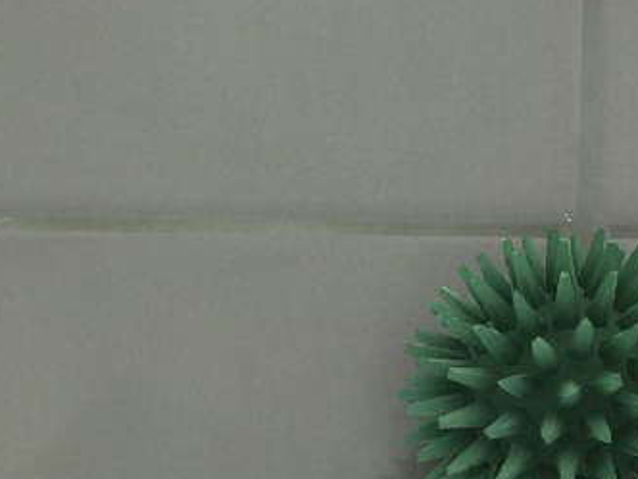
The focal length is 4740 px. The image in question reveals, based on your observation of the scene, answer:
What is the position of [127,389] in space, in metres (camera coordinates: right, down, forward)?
(-0.024, 0.019, 0.607)

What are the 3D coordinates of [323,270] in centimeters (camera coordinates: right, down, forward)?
(0.1, 0.4, 61.7)

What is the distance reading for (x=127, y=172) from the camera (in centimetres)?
62.9

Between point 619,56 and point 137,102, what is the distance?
6.5 cm

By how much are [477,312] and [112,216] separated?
0.213 feet

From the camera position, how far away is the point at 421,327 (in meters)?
0.611

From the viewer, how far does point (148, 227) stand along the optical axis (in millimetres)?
624

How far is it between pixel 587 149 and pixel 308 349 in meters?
0.049

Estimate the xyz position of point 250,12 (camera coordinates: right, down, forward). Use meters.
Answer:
(-0.009, -0.031, 0.646)

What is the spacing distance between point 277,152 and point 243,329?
0.030 metres

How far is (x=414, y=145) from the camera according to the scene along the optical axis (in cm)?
63.0

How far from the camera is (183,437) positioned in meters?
0.601

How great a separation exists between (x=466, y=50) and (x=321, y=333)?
0.051 m

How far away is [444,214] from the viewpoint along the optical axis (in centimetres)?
62.2

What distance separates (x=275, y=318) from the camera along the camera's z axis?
0.613 metres

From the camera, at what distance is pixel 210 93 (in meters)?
0.637

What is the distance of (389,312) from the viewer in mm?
612
